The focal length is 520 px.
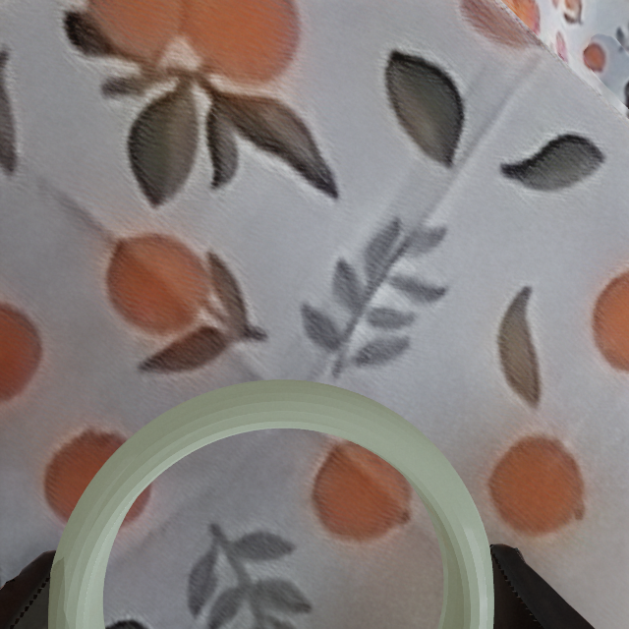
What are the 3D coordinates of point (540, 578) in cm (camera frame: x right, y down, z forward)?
(3.5, 4.1, 8.2)

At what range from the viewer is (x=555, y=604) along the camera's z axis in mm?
75

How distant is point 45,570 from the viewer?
0.082 metres

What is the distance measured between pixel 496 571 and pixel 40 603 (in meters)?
0.072

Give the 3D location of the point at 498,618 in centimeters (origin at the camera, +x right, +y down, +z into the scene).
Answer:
(3.0, 5.0, 8.5)

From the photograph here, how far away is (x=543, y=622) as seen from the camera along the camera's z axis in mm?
72

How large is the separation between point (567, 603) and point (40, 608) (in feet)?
0.256

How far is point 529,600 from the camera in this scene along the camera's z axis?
0.251 feet

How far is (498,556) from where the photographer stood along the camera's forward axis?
8.7cm

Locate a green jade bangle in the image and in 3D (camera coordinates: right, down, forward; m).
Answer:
[132,462], at (-0.028, 0.023, 0.081)

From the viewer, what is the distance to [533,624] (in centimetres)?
7.3

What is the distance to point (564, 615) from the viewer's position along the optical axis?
7.3 centimetres

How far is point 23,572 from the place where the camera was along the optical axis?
82 millimetres
